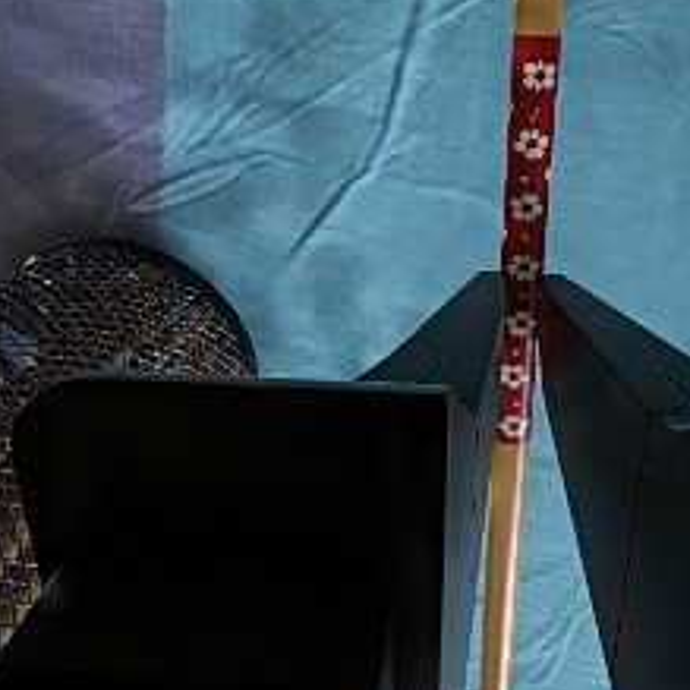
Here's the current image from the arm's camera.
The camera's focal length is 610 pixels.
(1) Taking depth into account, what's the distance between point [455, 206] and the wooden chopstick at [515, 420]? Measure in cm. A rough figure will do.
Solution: That's roughly 6 centimetres.
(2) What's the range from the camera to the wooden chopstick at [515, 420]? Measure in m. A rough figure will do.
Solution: It's about 0.12 metres away.
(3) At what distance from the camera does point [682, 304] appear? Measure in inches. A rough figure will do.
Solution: Close to 6 inches.
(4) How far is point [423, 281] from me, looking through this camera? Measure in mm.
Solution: 172 millimetres from the camera.
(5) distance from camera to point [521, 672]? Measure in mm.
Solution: I'd say 261 millimetres.
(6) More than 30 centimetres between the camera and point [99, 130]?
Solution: no
